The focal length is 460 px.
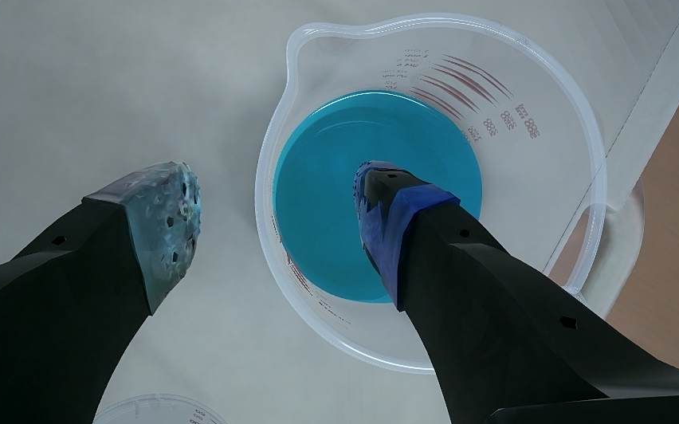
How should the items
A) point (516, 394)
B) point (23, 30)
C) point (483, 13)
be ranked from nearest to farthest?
point (516, 394) < point (23, 30) < point (483, 13)

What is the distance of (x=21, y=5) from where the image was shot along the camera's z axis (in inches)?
6.83

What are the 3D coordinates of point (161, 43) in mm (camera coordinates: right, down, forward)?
(-71, -68, 182)

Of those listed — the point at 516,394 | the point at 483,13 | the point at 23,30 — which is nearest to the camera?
the point at 516,394

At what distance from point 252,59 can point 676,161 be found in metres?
0.48

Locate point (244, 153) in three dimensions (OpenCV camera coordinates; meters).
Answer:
(-0.039, -0.024, 0.189)

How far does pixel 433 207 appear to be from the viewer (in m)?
0.09

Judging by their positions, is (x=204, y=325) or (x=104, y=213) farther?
(x=204, y=325)

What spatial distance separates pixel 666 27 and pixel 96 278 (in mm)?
262

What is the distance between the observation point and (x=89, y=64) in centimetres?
17.8

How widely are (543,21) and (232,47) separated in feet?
0.46

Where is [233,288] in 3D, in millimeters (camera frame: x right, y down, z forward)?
(-43, 31, 191)

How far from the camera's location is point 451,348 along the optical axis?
8.4cm

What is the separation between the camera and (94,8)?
0.583ft

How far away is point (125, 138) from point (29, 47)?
0.05 metres

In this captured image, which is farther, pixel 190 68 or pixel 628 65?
pixel 628 65

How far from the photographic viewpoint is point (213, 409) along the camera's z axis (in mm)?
191

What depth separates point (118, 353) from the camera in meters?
0.09

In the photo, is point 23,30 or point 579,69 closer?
point 23,30

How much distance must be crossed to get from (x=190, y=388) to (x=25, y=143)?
11.6cm

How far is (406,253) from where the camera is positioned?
9.5 cm

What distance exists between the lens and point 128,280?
0.299 ft
